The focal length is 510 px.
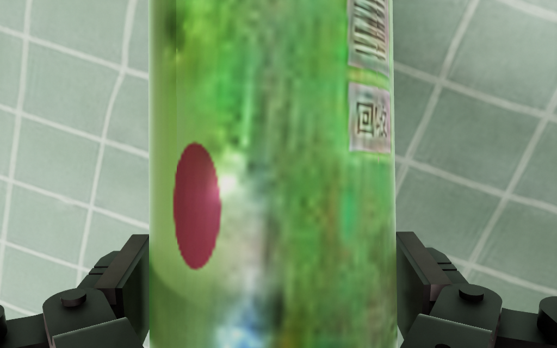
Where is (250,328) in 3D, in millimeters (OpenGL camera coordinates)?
(-6, -33, -107)

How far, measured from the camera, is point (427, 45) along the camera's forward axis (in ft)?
0.707

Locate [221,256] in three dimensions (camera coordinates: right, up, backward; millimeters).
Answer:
(-12, -18, -109)

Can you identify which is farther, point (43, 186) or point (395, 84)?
point (43, 186)

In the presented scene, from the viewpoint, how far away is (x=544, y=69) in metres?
0.213

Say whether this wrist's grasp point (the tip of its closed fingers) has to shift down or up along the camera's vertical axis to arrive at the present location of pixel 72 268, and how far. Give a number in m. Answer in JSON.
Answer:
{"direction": "down", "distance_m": 0.026}

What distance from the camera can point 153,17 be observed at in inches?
4.95

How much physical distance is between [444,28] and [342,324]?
14.8 centimetres

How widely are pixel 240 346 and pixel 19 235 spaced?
0.220 metres

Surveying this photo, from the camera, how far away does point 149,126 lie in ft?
0.427

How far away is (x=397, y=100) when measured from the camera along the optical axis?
227 mm

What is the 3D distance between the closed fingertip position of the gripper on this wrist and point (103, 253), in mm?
158

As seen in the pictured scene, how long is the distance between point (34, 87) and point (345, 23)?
192 millimetres

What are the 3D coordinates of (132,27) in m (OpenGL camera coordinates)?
(-0.067, 0.067, -0.234)

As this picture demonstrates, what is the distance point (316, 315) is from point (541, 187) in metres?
0.166

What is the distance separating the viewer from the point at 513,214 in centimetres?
23.6

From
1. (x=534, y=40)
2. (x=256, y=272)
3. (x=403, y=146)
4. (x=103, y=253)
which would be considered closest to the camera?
(x=256, y=272)

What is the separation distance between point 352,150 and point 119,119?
0.167 metres

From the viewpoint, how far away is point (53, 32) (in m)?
0.239

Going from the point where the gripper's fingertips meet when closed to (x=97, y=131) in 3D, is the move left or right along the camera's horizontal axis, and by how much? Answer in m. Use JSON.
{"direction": "left", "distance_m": 0.089}

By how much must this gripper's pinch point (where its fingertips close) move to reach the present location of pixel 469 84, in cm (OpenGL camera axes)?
(8.4, 6.5, -6.8)

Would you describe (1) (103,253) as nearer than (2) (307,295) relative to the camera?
No

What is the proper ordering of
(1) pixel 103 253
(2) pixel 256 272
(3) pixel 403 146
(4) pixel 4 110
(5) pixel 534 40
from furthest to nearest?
(1) pixel 103 253 > (4) pixel 4 110 > (3) pixel 403 146 > (5) pixel 534 40 > (2) pixel 256 272

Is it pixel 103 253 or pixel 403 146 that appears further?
pixel 103 253

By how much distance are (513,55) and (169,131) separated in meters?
0.160

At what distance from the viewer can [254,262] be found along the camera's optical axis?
0.353 ft

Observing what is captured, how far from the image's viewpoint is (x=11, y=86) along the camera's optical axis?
252 mm
